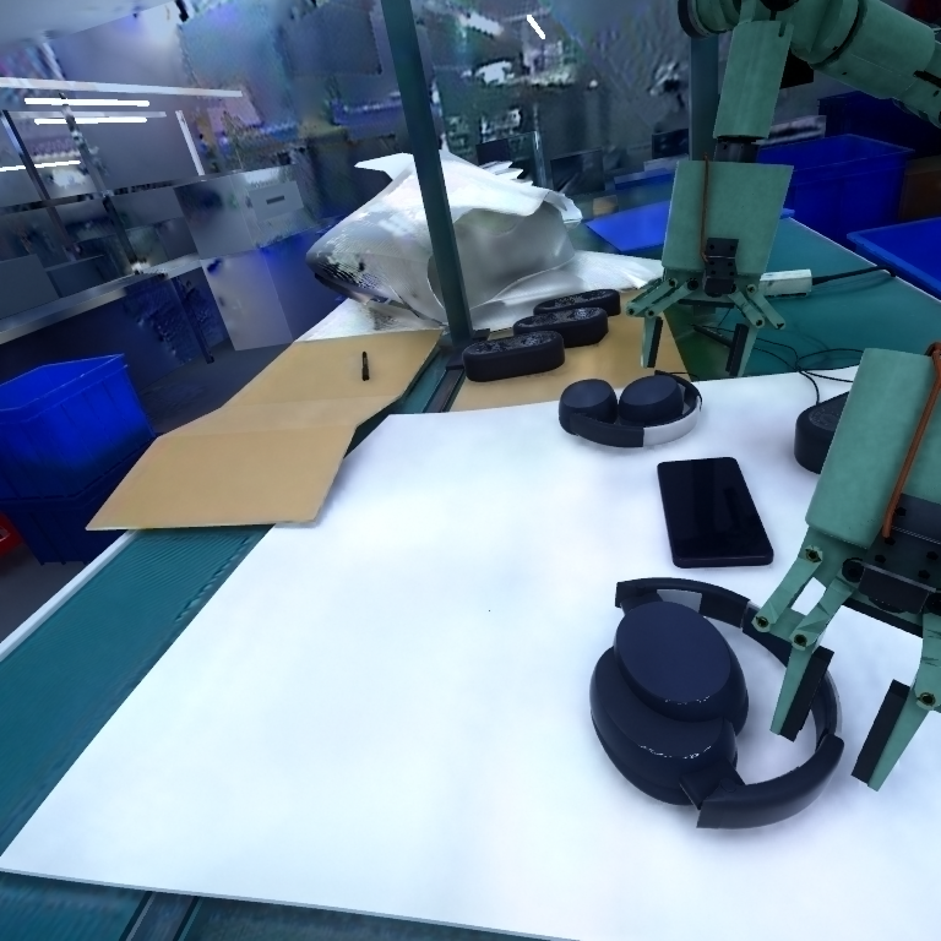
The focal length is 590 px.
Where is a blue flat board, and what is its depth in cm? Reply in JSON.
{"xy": [650, 234], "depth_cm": 173.0}
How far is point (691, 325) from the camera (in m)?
1.032
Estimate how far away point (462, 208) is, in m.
1.220
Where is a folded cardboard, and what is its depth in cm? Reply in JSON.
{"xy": [298, 398], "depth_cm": 104.0}
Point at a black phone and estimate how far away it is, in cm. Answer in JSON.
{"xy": [703, 526], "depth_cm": 52.9}
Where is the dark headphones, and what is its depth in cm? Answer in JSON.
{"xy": [678, 734], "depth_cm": 33.0}
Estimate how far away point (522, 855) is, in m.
0.329
